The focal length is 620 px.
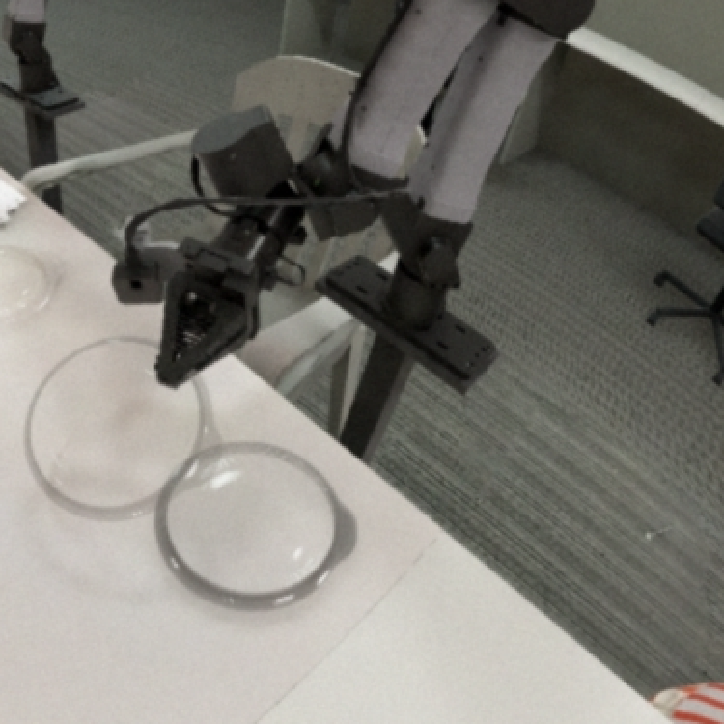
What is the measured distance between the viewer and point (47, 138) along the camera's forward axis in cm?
98.4

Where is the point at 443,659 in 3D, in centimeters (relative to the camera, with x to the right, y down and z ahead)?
(7.2, 22.8, 44.2)

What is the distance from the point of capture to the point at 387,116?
47.1 centimetres

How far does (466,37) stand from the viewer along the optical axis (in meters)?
0.436

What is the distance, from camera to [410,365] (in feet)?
2.405

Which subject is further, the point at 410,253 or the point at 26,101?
the point at 26,101

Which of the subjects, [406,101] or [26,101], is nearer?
[406,101]

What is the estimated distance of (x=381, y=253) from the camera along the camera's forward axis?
3.351 ft

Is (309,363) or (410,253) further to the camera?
(309,363)

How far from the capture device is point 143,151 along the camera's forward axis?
3.337 feet

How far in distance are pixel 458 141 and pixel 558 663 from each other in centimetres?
44.4

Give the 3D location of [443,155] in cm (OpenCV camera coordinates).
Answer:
(7.7, -17.9, 52.1)

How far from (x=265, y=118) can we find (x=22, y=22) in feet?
2.253

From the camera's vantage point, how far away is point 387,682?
1.373 ft

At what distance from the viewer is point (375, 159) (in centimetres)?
49.0

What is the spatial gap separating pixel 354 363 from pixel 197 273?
0.762 m

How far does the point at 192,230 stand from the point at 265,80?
1.114 ft
